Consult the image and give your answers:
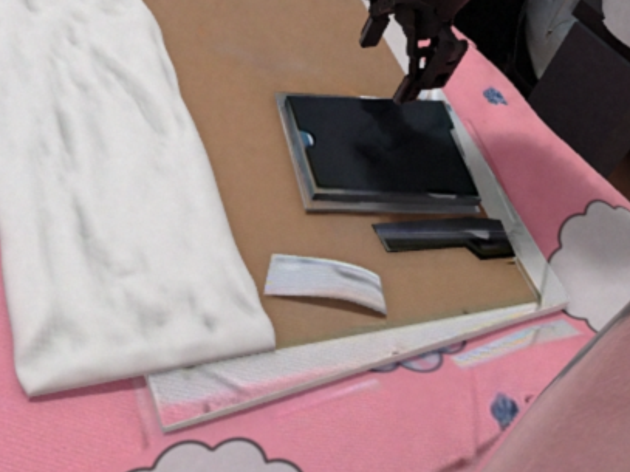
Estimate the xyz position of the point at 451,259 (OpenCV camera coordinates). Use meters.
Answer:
(0.141, 0.025, 0.875)

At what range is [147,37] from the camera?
3.032 feet

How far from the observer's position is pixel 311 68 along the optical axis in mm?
1004

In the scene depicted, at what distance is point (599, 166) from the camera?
1353 mm

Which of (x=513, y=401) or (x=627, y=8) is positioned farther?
(x=627, y=8)

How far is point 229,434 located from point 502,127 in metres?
0.55

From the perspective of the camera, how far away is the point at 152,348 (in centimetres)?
68.5

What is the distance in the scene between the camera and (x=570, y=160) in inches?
40.73

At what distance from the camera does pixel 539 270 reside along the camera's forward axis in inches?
35.46

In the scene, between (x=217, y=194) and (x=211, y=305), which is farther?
(x=217, y=194)

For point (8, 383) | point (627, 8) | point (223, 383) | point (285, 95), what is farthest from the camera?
point (627, 8)

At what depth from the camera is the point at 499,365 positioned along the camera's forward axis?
81.3 cm

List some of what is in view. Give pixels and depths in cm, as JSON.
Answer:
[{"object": "long white cloth", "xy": [44, 36], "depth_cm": 87.5}, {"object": "white paper strip", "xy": [361, 288], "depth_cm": 79.9}]

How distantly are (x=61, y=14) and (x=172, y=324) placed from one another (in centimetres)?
40.3

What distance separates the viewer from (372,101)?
3.179 feet

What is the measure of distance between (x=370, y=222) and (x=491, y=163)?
202 mm

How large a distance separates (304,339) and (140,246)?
170mm

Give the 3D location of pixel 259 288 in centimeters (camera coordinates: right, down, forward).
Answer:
(-5.2, 4.9, 77.8)
